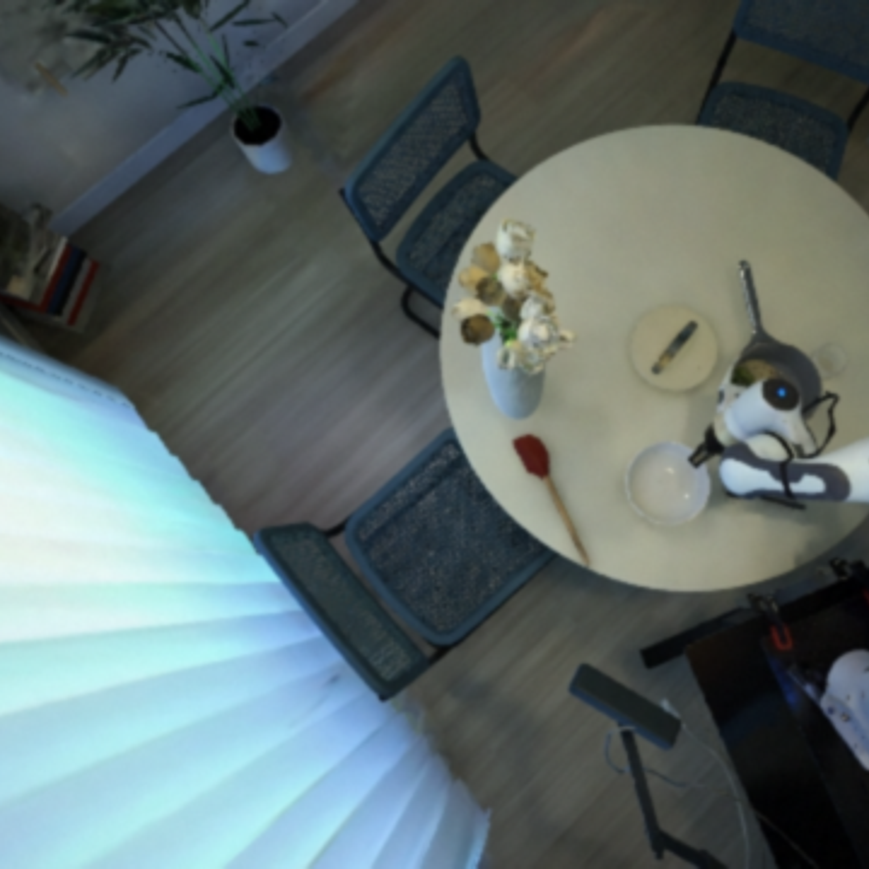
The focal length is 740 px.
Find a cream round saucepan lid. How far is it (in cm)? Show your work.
Position in the image: (684, 363)
Opposite edges: (630, 348), (716, 348)
Size in pixels = 716 - 630 = 86 px
Physical size: about 20.0 cm
Distance = focal length * physical size / size in pixels = 740 * 20.0 / 86 = 172.1 cm
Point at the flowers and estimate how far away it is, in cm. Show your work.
Position in the image: (529, 348)
Opposite edges: (482, 244), (533, 373)
Size in pixels = sqrt((533 - 482)^2 + (373 - 244)^2) = 139 px
Physical size: about 21.5 cm
Distance = focal length * physical size / size in pixels = 740 * 21.5 / 139 = 114.5 cm
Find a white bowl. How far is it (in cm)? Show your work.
Position in the image: (660, 483)
Opposite edges: (625, 482), (709, 482)
Size in pixels = 709 - 625 = 84 px
Physical size: about 18.1 cm
Distance = focal length * physical size / size in pixels = 740 * 18.1 / 84 = 159.5 cm
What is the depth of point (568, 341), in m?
1.178
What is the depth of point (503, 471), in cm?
168.0
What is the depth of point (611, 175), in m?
1.826
